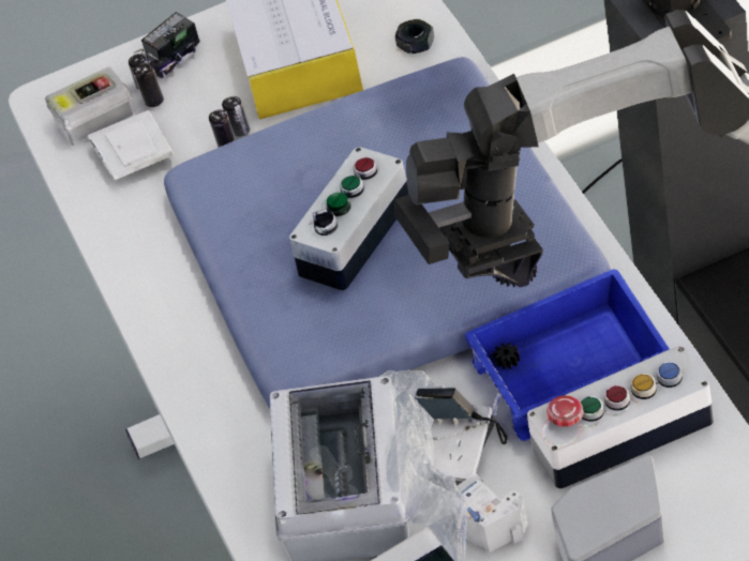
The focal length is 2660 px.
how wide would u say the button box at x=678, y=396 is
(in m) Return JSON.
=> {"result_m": 0.10}
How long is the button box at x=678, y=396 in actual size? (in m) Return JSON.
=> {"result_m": 0.21}
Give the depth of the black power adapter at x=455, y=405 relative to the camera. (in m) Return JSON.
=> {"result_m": 3.09}
